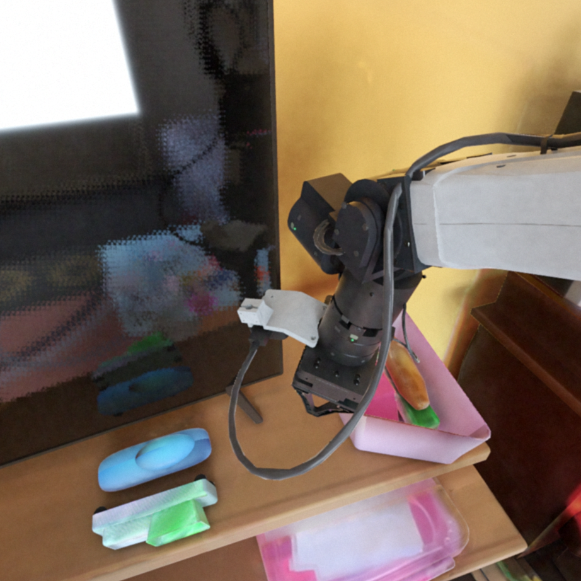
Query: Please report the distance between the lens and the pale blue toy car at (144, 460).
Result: ~45.6 centimeters
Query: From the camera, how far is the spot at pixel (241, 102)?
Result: ~33.0 centimeters
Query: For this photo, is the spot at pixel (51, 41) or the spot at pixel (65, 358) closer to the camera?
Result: the spot at pixel (51, 41)
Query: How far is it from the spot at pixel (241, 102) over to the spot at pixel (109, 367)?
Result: ~31.6 centimeters
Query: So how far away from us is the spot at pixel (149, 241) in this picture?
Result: ~37.1 centimeters
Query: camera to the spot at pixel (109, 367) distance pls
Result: ~43.9 centimeters
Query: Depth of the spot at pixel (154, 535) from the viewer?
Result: ~40.2 centimeters
